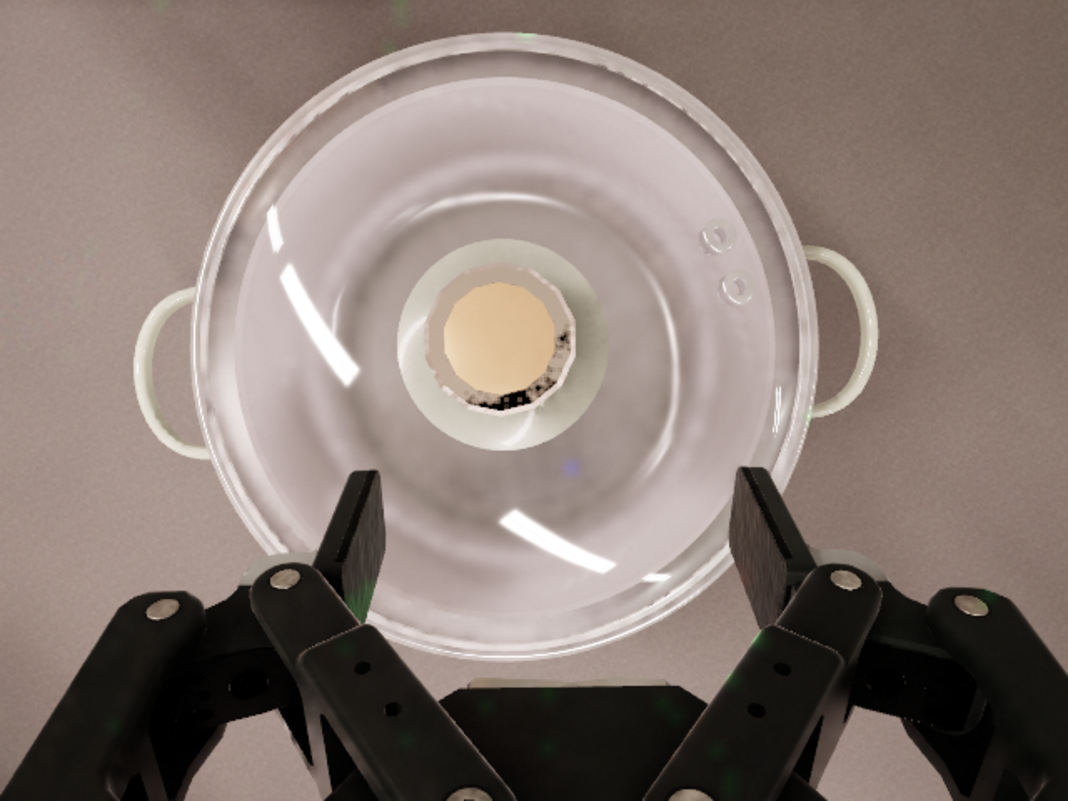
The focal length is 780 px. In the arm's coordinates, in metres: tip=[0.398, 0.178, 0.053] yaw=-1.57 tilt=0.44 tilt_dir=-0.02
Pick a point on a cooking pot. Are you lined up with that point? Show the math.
Cooking pot: at (141, 351)
Spot straight below the gripper: (547, 449)
Offset right in the image ≈ -0.166 m
Offset up in the image ≈ 0.038 m
Image right, in the arm's axes = (cos(yaw), sin(yaw)) = (cos(-1.57), sin(-1.57)) = (0.001, -1.000)
Image up, in the arm's axes = (-sin(yaw), cos(yaw)) = (1.000, 0.001)
Move = offset right * image right + offset up * image up = -0.166 * (0.001, -1.000) + 0.038 * (1.000, 0.001) = (0.038, 0.166) m
New position = tip + move = (0.398, 0.178) + (0.038, 0.166) = (0.436, 0.344) m
Distance to move = sqrt(0.038^2 + 0.166^2) = 0.170 m
Lined up (within 0.02 m)? 0.170 >= 0.02, so no
